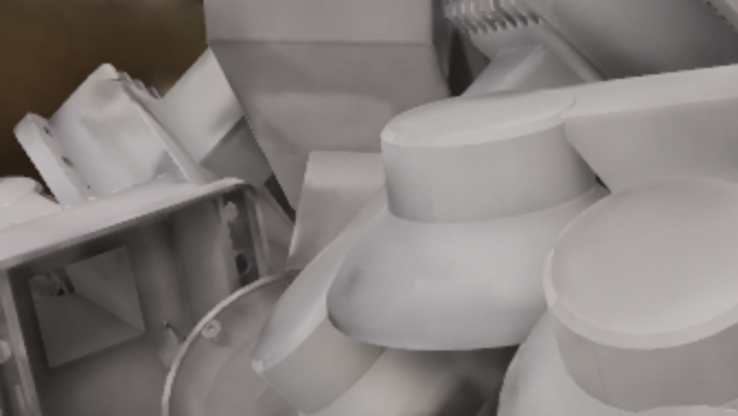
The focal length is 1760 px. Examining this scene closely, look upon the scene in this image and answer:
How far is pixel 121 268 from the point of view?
1.885ft

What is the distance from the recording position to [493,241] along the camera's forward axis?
0.389 metres

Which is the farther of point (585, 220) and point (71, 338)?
point (71, 338)

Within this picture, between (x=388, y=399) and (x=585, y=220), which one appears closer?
(x=585, y=220)

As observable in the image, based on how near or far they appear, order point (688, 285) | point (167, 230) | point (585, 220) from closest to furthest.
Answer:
point (688, 285) < point (585, 220) < point (167, 230)

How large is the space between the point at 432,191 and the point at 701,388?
0.089 meters

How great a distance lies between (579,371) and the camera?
34.5 centimetres

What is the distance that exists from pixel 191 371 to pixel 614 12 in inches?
7.02

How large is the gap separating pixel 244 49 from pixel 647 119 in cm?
16.7

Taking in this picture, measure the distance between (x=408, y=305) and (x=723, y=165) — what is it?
79 mm

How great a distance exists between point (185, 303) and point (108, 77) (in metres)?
0.104

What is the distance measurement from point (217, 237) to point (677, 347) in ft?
0.797

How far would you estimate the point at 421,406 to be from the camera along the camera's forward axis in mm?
438

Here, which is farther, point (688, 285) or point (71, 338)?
point (71, 338)

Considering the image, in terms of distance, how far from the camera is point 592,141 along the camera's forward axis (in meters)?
0.397

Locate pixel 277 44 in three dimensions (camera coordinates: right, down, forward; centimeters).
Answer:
(-2.7, -4.8, 52.2)

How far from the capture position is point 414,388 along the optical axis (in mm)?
440

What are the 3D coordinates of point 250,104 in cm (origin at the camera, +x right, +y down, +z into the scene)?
(-3.7, -3.3, 55.4)

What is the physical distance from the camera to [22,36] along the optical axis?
0.703m

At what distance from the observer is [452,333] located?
38.3 cm

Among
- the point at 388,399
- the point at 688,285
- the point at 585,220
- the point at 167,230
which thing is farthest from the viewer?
the point at 167,230

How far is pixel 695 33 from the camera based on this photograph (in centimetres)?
45.3

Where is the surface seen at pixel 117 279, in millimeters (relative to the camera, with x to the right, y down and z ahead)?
(-83, 24, 581)
